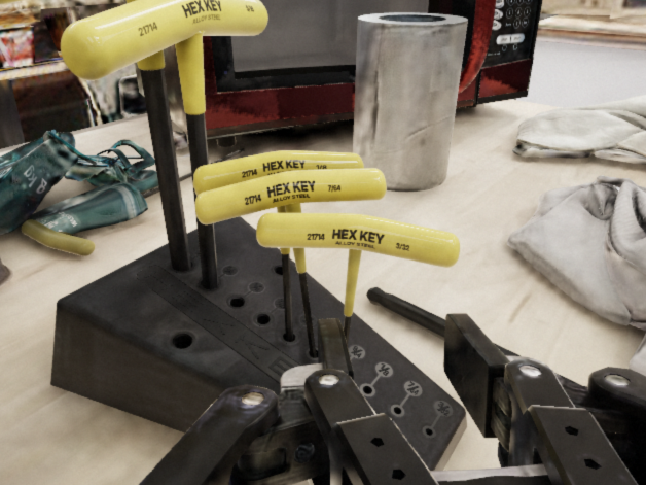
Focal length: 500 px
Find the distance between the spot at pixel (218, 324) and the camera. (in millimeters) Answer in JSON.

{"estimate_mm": 259}

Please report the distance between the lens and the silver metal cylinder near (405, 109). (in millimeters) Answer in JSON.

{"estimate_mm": 450}

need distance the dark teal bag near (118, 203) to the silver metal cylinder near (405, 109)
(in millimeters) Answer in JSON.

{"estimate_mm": 266}

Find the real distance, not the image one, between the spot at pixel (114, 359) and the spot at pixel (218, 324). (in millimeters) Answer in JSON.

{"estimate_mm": 53}

